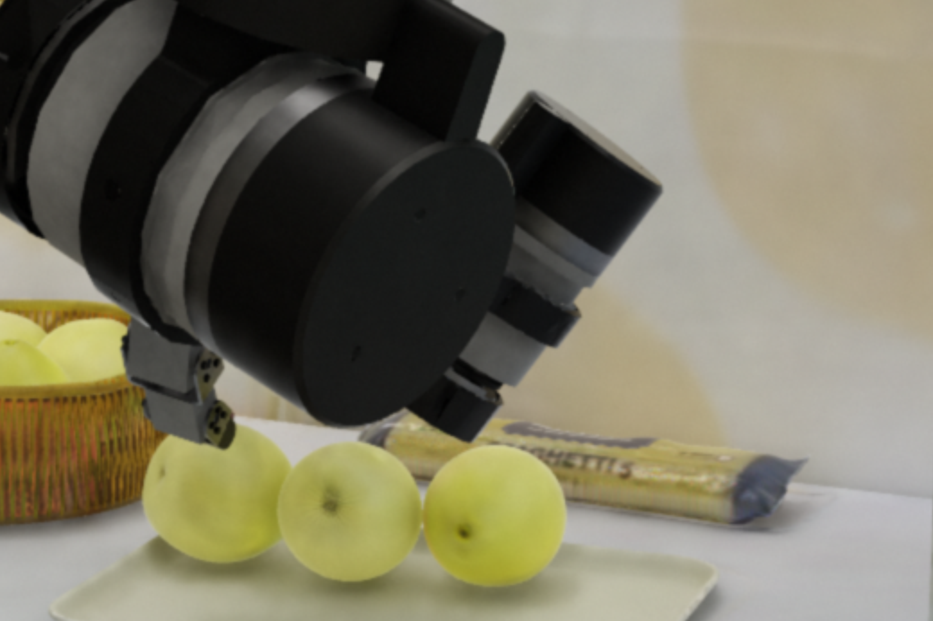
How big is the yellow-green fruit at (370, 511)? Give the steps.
Real size ≈ 7.4 cm
Endpoints: (278, 511), (421, 511)
Apparent size = 421 - 278 = 143 px
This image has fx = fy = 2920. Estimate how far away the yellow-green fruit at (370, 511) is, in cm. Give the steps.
Distance = focal length · real size / apparent size = 2920 · 7.4 / 143 = 151.1 cm
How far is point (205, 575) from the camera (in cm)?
154.0
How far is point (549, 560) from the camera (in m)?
1.52
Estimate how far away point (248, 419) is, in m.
1.88
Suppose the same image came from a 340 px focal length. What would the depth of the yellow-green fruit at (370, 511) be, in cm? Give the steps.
Distance = focal length · real size / apparent size = 340 · 7.4 / 143 = 17.6 cm
